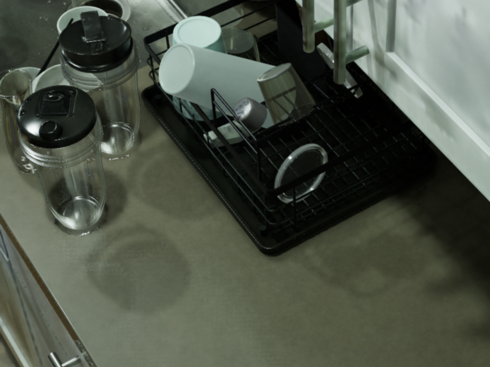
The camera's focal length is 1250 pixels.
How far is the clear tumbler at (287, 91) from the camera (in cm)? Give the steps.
Real size ≈ 5.3 cm
Edge pixels: (265, 103), (303, 84)
Size in pixels = √((303 - 265)² + (103 - 84)²) = 42 px
Distance = focal length · real size / size in pixels = 1250 · 5.3 / 42 = 157.7 cm
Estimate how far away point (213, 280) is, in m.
1.621
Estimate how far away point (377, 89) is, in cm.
178.8
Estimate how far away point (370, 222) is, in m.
1.686
